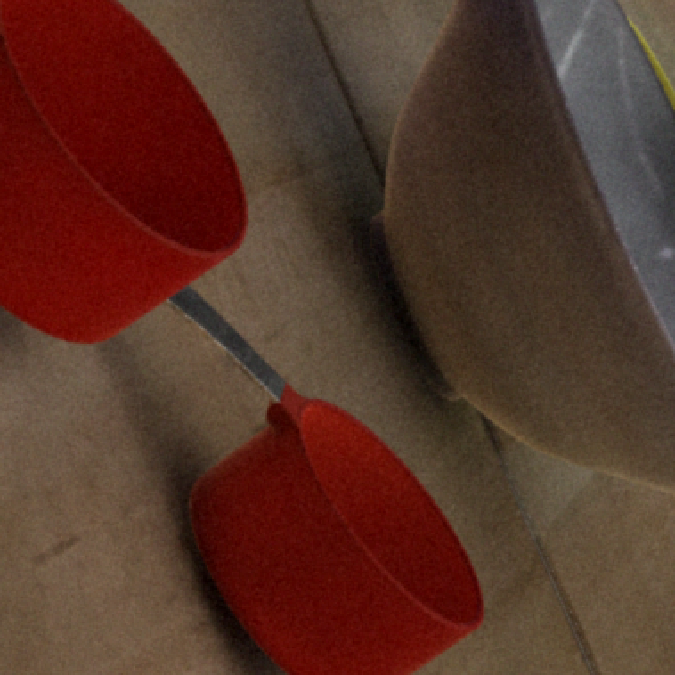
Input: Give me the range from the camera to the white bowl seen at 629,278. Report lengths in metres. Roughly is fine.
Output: approximately 1.2 metres
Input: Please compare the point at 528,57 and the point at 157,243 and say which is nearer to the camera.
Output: the point at 157,243
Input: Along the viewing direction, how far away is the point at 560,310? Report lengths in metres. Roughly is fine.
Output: approximately 1.2 metres
